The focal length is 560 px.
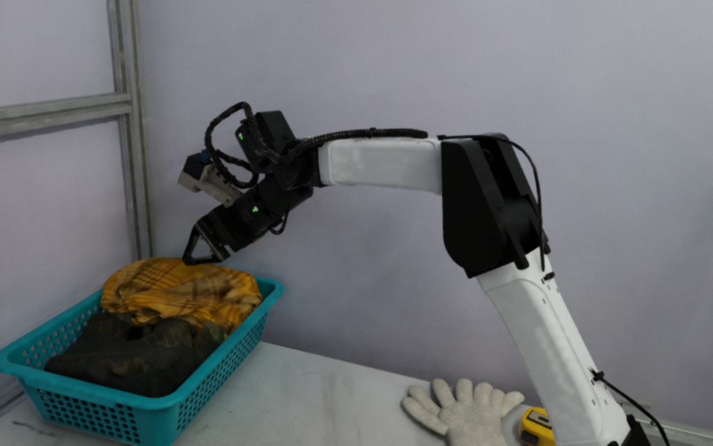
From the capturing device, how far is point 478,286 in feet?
2.794

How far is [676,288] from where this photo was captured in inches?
30.11

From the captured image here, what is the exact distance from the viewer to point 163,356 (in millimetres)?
677

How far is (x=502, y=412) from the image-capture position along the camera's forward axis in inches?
30.94

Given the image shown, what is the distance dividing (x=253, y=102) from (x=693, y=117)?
1.994ft

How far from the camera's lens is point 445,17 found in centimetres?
74.6

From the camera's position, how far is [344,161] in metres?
0.639

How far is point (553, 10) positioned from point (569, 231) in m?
0.295

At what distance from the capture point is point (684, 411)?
81.5 centimetres

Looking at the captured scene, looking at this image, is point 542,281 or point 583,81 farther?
point 583,81

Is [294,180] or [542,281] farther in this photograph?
[294,180]

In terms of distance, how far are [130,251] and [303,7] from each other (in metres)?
0.527

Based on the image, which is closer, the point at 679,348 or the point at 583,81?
the point at 583,81

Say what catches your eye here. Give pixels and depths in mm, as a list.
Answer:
- white gloves (482, 407): 779 mm
- teal plastic basket (163, 417): 650 mm

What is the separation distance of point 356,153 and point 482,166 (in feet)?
0.522

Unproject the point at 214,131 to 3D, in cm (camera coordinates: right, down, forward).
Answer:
(-23.1, -14.8, 90.6)

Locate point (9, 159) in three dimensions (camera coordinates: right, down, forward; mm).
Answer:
(-459, -84, 739)

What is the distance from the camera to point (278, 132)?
28.73 inches
